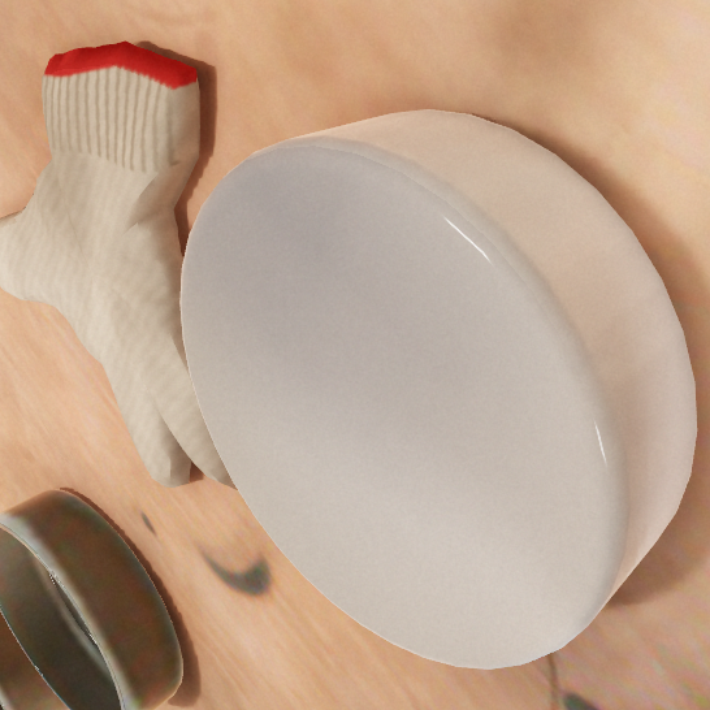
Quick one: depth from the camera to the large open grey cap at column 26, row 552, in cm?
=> about 43.5 cm
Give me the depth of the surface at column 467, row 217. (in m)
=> about 0.126 m
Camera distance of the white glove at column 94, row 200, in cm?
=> about 24.5 cm
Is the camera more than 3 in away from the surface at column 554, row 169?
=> yes
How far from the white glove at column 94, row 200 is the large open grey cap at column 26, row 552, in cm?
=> about 25.6 cm
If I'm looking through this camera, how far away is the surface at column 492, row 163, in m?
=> about 0.138 m
